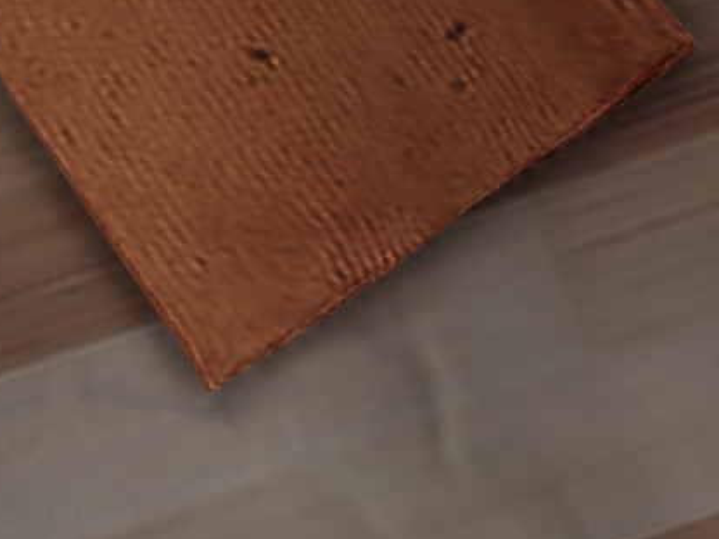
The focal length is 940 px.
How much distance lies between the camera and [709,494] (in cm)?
15.1

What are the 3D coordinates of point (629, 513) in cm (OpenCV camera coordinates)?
(4.3, 3.9, 15.1)

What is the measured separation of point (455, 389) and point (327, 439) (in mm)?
23

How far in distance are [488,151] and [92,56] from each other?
67 millimetres

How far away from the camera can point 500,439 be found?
0.503 ft

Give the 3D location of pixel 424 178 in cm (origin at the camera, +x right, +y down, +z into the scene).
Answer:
(1.0, -1.5, 15.1)

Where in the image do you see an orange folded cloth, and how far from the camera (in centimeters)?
(272, 118), 15.3 centimeters

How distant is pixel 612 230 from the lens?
0.522 feet

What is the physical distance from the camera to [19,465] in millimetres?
153

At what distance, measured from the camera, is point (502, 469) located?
0.500ft

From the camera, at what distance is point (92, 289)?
0.16 meters

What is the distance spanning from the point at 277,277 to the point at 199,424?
28 millimetres

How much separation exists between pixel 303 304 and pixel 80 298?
4.0 cm

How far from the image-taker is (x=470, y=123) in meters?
0.15

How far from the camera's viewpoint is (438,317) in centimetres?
15.7
